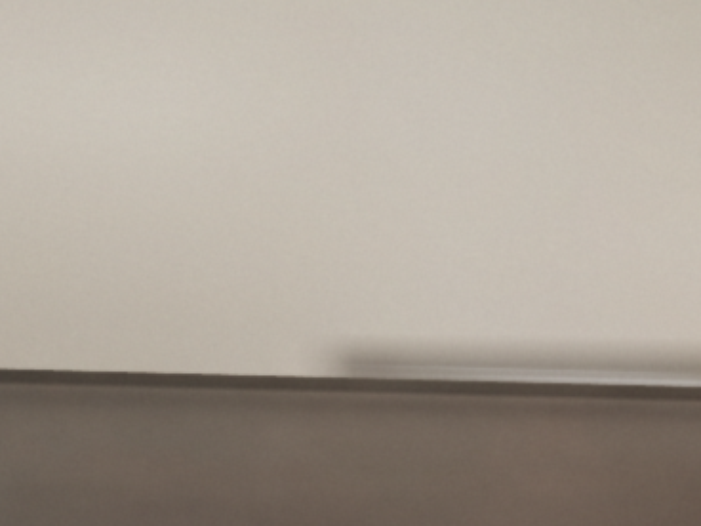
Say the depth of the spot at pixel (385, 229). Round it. Roughly 6 inches.
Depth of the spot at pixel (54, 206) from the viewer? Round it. Roughly 6 inches.
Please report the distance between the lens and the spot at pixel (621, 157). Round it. Roughly 6 inches.
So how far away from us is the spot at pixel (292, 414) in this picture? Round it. Roughly 5 inches.
